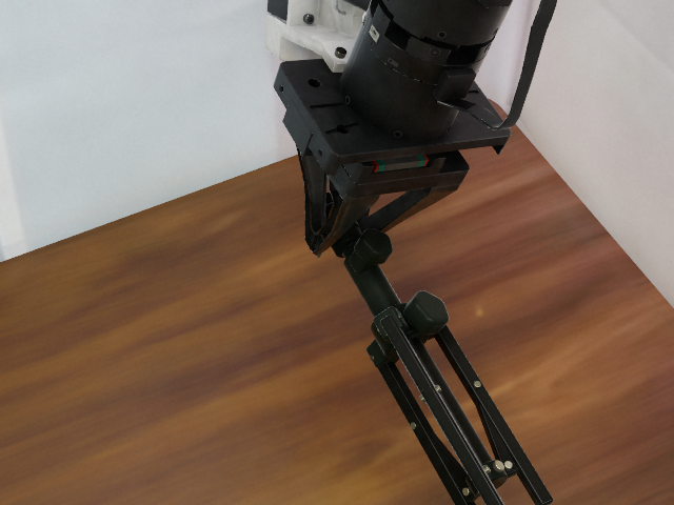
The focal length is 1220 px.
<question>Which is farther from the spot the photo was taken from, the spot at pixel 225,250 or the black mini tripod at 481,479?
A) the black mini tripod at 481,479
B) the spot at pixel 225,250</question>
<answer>B</answer>
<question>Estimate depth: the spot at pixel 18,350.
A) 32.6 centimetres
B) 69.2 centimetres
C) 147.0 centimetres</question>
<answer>B</answer>
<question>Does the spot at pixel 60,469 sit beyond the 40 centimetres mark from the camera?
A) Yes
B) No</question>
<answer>A</answer>
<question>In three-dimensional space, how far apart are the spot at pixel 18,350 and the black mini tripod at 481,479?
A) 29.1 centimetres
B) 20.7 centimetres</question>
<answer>A</answer>
